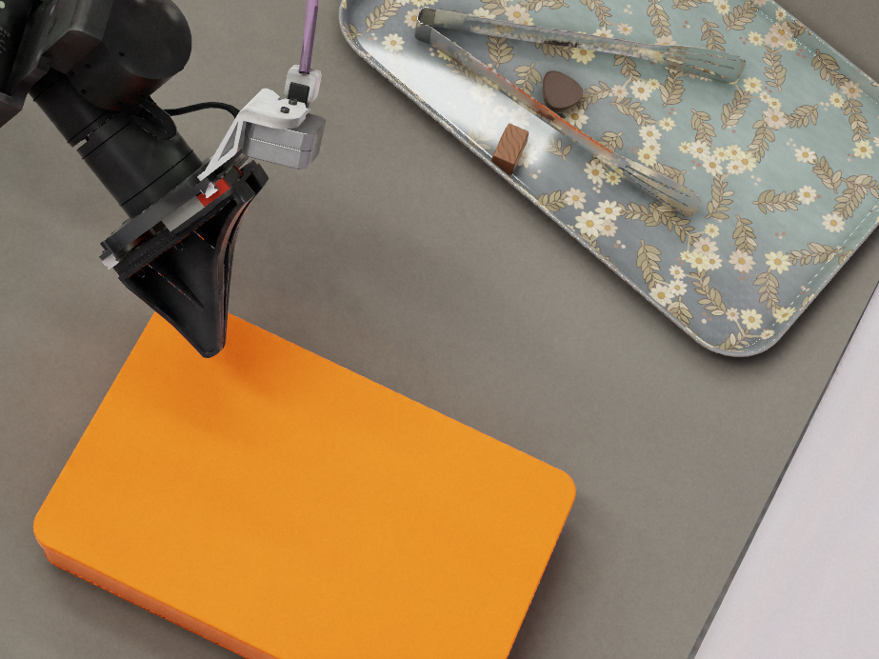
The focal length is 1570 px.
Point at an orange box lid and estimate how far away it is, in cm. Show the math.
Pixel: (349, 483)
Opposite edges: (95, 413), (524, 616)
Apparent size = √((524 − 95)² + (616 − 413)²) = 475 px
Physical size ≈ 32.0 cm
Depth = focal length × physical size ÷ apparent size = 1570 × 32.0 ÷ 475 = 105.8 cm
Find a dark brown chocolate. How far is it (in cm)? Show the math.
Pixel: (556, 83)
Opposite edges: (542, 80), (575, 104)
Apparent size = √((575 − 542)² + (104 − 80)²) = 41 px
Physical size ≈ 3.3 cm
Depth = focal length × physical size ÷ apparent size = 1570 × 3.3 ÷ 41 = 126.4 cm
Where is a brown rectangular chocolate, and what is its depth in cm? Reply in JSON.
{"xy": [512, 143], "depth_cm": 123.6}
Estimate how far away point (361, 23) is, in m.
1.281
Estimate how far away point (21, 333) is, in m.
1.145
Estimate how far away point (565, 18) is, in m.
1.305
